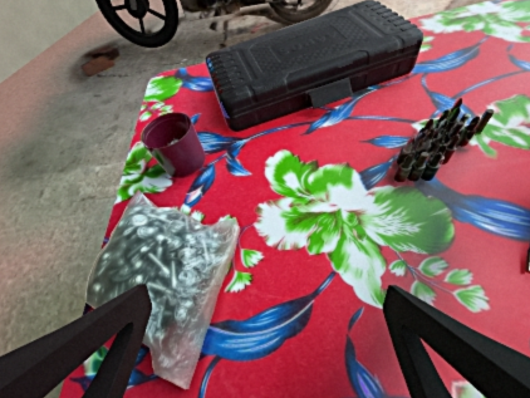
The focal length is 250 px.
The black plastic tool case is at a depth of 29.0 cm.
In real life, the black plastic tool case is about 24.3 cm long.
